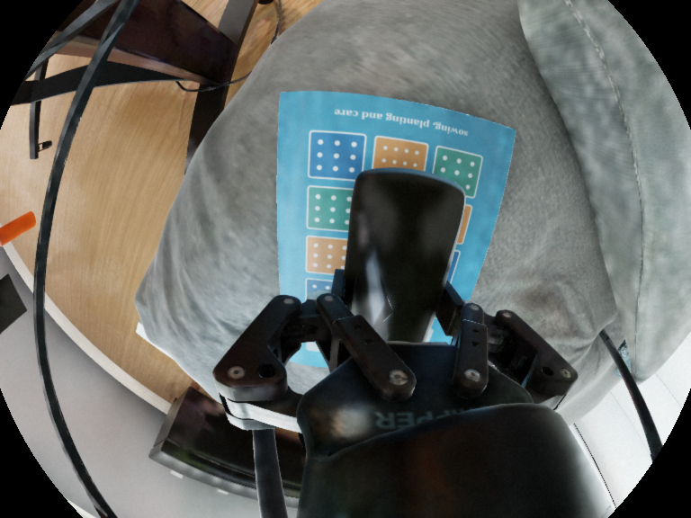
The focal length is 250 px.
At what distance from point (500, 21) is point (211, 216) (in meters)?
0.34

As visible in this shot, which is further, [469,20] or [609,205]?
[609,205]

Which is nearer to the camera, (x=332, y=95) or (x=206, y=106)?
(x=332, y=95)

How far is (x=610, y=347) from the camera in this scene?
32.1 cm

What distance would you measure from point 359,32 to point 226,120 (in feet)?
0.58

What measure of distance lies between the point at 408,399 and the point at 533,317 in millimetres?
385

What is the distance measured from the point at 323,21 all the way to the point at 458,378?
1.067 ft

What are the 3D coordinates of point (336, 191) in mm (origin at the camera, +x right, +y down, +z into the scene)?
(-6, -43, 156)

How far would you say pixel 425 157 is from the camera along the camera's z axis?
0.14 metres

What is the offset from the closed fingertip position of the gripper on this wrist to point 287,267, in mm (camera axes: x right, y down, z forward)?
(-73, -11, 17)

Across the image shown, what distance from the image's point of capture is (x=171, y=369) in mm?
1067

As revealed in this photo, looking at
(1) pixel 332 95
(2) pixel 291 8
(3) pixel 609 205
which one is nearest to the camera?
(1) pixel 332 95

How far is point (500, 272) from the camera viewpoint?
0.25 m

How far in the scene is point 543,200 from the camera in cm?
19.5

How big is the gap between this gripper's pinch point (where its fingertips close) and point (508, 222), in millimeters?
140

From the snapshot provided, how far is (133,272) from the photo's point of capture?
2.647 ft

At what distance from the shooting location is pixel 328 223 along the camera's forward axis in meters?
0.17

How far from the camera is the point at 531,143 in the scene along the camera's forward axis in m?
0.16

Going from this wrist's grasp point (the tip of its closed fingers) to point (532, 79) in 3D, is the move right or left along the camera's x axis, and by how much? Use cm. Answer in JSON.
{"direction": "right", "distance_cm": 13.4}

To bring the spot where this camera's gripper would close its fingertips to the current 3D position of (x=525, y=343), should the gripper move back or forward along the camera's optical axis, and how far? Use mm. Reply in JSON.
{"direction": "back", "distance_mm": 77}

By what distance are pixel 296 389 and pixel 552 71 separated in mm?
478

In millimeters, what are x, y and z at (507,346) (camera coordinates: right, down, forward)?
(90, 49, 116)

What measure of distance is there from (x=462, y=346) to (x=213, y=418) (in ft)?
4.64

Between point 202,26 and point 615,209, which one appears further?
point 202,26

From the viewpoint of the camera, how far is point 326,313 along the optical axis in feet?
0.35

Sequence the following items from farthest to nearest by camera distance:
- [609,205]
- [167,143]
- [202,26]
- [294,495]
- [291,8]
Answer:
[294,495] → [167,143] → [291,8] → [202,26] → [609,205]

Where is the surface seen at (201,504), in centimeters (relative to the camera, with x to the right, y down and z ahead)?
(-87.7, 149.9, 84.6)
